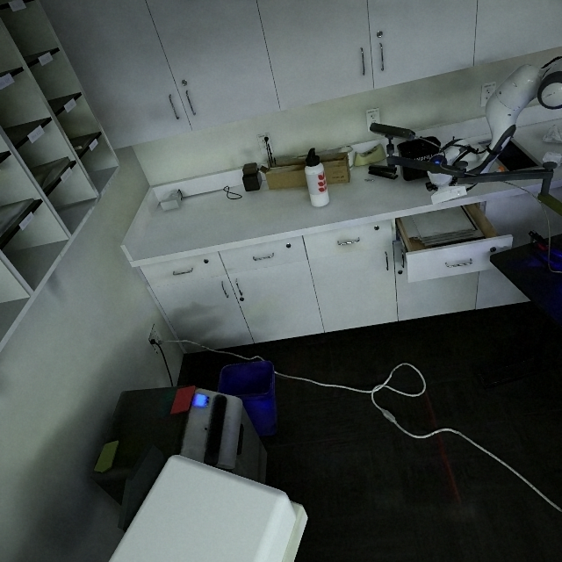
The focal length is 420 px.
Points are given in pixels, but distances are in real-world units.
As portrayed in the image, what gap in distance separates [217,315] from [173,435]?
0.939m

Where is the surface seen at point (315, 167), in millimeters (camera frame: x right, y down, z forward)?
(164, -538, 1985)

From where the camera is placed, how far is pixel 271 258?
214.0 centimetres

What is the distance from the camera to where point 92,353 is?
169.0cm

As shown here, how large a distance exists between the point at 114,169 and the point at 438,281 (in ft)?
5.459

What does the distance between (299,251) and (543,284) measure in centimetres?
105.5

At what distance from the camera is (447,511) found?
1.734 metres

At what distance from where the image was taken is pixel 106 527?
62.60 inches

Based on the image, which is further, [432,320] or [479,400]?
[432,320]

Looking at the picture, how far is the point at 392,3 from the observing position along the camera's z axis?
1.683m

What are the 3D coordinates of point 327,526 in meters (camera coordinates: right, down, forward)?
(0.200, 1.046, 1.790)

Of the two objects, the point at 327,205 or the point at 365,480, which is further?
the point at 327,205

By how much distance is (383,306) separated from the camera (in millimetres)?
2355

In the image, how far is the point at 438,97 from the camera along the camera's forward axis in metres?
2.221

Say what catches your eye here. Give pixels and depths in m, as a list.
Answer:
- brown cardboard box (292, 176): 2.279 m
- small dark block (252, 169): 2.350 m
- cupboard door (277, 299): 2.318 m

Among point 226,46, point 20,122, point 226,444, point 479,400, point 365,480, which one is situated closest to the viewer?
point 20,122

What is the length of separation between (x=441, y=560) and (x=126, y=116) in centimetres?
230.2

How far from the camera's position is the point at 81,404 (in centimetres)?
156.7
